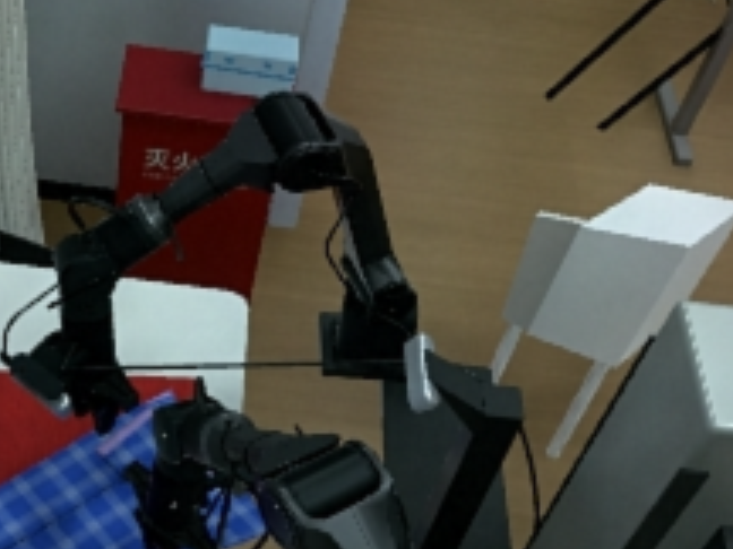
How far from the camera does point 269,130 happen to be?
1.23 meters

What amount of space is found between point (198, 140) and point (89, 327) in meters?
1.19

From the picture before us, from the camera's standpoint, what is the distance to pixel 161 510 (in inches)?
49.22

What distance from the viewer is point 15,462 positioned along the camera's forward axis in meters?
1.45

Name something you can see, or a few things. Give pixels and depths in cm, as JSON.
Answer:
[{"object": "red box lid", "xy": [144, 83], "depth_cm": 238.3}, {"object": "white box", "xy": [256, 55], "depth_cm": 234.8}]

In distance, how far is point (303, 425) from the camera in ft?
8.56

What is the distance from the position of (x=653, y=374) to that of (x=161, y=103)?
4.599ft

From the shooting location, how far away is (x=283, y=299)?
2847 mm

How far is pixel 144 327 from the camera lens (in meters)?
1.74

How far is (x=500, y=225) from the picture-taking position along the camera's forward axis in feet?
10.42

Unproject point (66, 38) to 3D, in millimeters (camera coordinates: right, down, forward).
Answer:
(-643, -506, 2596)

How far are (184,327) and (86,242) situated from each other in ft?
1.77

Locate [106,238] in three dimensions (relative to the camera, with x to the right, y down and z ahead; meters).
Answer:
(-0.262, -0.036, 1.220)

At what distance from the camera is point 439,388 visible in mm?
1154
